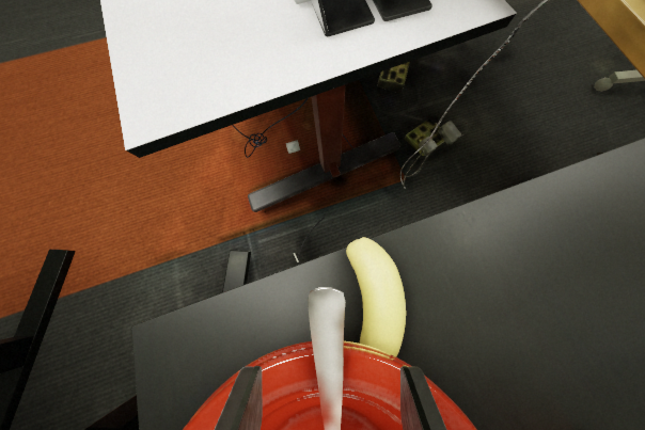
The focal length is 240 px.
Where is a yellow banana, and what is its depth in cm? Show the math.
Pixel: (368, 259)
Edge pixels: (362, 299), (403, 293)
Size in pixels = sqrt((403 - 362)**2 + (299 - 293)**2) = 41 px
Actual size ~ 2.8 cm
Distance = focal length * actual size / size in pixels = 240 * 2.8 / 41 = 16.4 cm
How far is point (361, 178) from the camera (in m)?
0.99
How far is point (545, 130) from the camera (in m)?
1.05
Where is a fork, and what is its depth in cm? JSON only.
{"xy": [323, 317], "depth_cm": 10.7}
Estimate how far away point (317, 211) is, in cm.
94.5
